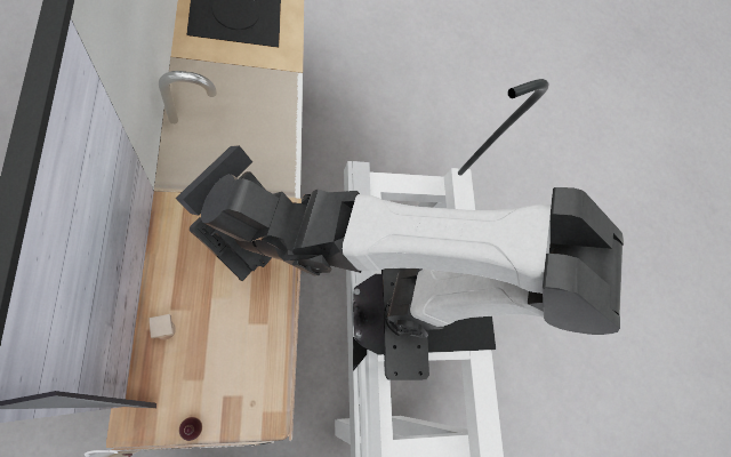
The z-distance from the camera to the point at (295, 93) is 896 millimeters.
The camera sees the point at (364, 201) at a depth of 457 millimeters.
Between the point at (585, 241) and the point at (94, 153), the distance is 491 millimeters.
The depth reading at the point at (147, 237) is 751 millimeters.
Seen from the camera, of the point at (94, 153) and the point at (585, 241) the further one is the point at (94, 153).
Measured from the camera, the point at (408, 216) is 434 millimeters away.
